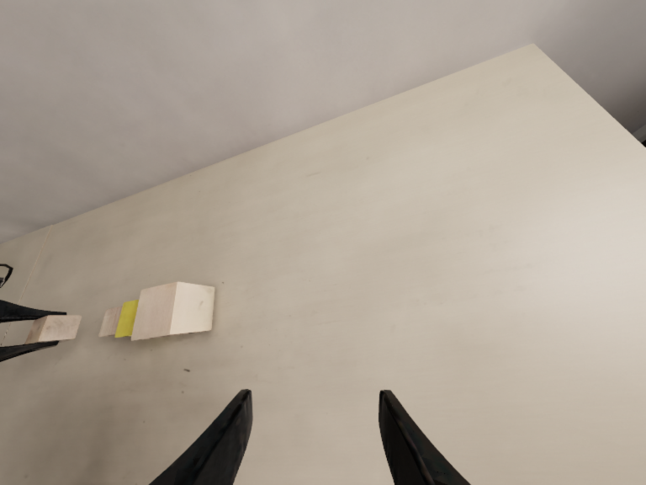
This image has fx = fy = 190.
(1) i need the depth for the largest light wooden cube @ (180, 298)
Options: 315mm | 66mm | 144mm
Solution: 315mm
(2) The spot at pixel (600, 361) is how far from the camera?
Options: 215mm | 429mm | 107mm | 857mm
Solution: 215mm
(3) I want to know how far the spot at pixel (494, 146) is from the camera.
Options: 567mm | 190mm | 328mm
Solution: 328mm
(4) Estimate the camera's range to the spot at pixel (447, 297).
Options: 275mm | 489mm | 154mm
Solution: 275mm
